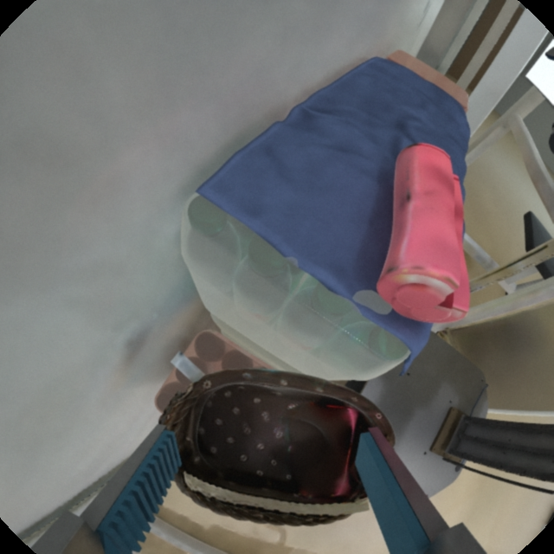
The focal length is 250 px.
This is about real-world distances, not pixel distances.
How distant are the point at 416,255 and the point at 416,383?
72.1cm

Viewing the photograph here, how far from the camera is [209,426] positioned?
1.039ft

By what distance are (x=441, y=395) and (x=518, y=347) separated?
0.388 meters

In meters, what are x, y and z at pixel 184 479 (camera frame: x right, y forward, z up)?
(-0.110, 0.220, -0.243)

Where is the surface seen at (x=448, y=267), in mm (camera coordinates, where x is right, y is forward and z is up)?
(98, 121, 6)

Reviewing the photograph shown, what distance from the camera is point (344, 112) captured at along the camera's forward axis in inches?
9.91

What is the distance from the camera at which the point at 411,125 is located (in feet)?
0.867

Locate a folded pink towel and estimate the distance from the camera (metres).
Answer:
[438,275], 0.121 metres

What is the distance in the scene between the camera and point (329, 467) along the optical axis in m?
0.312

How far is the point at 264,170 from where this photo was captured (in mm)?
201

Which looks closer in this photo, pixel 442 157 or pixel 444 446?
pixel 442 157

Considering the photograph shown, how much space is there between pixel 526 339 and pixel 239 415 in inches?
39.08

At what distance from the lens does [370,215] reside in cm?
21.0

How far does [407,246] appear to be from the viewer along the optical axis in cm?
14.1

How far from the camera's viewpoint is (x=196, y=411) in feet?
0.863

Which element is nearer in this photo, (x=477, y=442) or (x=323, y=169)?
(x=323, y=169)

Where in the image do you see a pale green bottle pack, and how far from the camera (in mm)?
(277,307), 202 mm

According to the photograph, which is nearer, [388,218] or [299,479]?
[388,218]

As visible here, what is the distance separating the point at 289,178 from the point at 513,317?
0.974 meters
